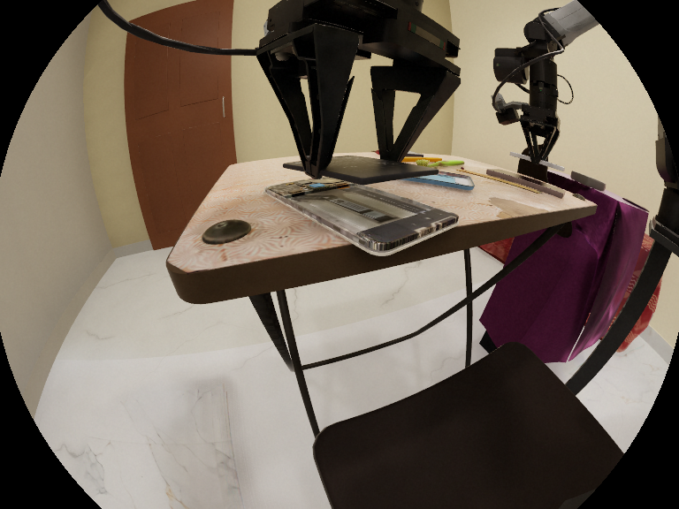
Looking at the dark dome cap located at x=222, y=229 and the open phone chassis located at x=362, y=213, the one further back is the open phone chassis.
Looking at pixel x=431, y=483 and pixel x=388, y=70, the one further back is pixel x=431, y=483.
Looking at pixel x=538, y=421 and pixel x=579, y=226, the one further back is pixel x=579, y=226.
Looking at pixel x=526, y=120 and pixel x=336, y=180, the one further back is pixel x=526, y=120.
The estimated distance from the open phone chassis located at x=362, y=213 to the dark dome cap located at x=222, y=229 is 8 cm.
